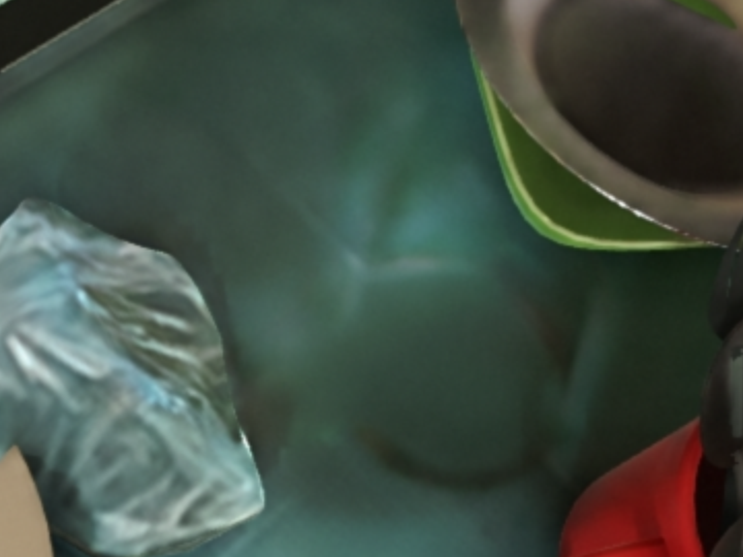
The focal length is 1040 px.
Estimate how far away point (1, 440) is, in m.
0.320
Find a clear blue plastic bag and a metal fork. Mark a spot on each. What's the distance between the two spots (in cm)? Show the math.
Clear blue plastic bag: at (79, 370), depth: about 32.7 cm
Metal fork: at (741, 304), depth: about 26.4 cm
Difference in the image plane: about 17.9 cm
Depth difference = 32.7 - 26.4 = 6.3 cm
Distance = sqrt(difference in the image plane^2 + depth difference^2) = sqrt(17.9^2 + 6.3^2) = 19.0 cm
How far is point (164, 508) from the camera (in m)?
0.331
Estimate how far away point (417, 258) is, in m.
0.393
